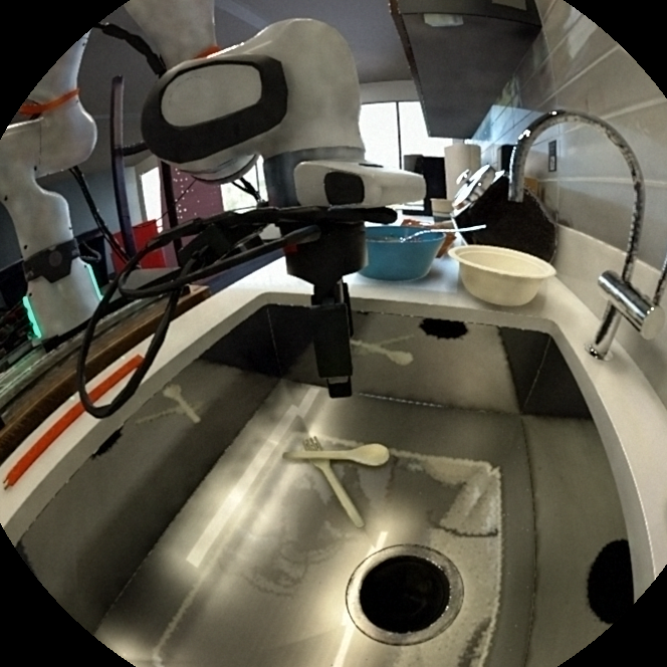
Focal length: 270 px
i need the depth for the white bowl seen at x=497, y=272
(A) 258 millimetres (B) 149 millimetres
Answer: (A) 258 millimetres
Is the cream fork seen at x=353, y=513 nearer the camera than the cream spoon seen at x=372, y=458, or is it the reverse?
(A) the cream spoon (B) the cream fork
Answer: (B) the cream fork
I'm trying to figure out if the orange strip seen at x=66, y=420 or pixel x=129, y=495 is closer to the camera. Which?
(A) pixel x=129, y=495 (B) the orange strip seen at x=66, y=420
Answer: (B) the orange strip seen at x=66, y=420
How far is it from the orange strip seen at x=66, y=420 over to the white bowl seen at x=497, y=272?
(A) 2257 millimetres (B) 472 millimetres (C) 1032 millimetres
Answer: (B) 472 millimetres
